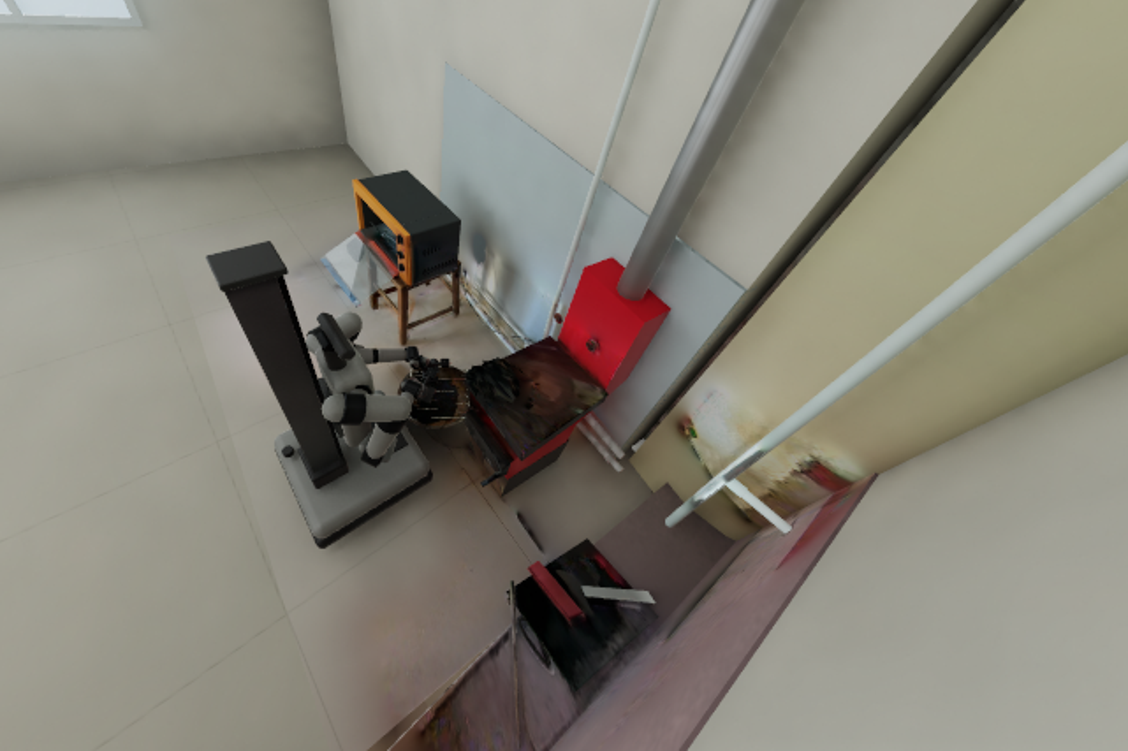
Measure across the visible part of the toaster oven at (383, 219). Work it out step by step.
Real size ≈ 56.1 cm
Edges: (368, 177), (407, 286)
Apparent size = √((407 - 368)² + (286 - 177)²) = 116 px
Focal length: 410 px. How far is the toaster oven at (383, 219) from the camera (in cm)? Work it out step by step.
Distance = focal length · real size / apparent size = 410 · 56.1 / 116 = 198.3 cm
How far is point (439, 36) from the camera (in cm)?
199.9
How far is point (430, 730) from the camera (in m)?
1.222
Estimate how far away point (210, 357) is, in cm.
205.8
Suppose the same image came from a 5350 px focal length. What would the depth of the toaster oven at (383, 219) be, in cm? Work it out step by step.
Distance = focal length · real size / apparent size = 5350 · 56.1 / 116 = 2587.4 cm
